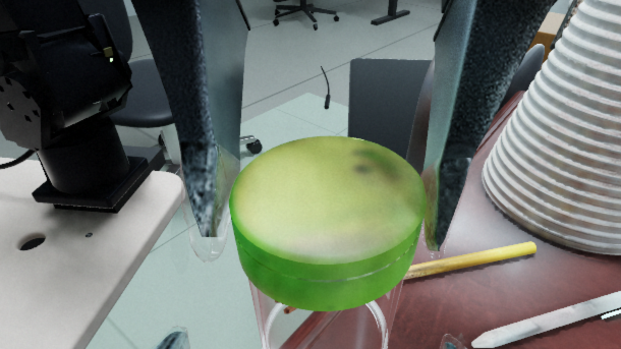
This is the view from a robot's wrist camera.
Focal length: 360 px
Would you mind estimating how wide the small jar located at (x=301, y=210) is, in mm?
45 millimetres.
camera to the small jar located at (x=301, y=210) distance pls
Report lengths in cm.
8.3 centimetres.
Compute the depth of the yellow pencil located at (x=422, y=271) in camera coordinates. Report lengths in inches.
10.5 inches.
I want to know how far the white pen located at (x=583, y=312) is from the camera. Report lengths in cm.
24.4 centimetres.
